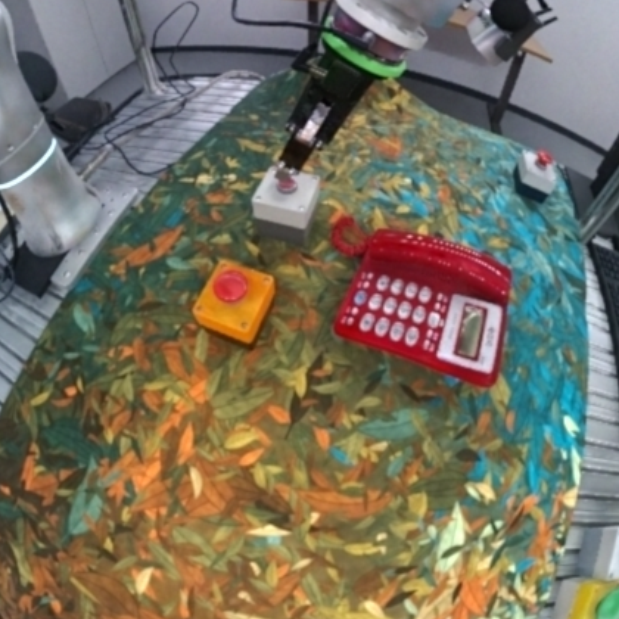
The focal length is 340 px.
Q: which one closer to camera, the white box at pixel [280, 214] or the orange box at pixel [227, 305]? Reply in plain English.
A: Going with the orange box.
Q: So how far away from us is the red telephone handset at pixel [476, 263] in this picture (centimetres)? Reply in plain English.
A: It's 38.9cm away.
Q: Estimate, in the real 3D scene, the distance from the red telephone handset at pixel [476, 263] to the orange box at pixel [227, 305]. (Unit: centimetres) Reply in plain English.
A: Just about 30.3cm.
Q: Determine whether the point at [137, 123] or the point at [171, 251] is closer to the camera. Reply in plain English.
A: The nearer one is the point at [171, 251].
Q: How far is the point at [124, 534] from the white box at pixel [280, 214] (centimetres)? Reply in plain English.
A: It's about 45.5cm.
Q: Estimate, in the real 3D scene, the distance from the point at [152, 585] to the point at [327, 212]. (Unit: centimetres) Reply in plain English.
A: ~57.4cm
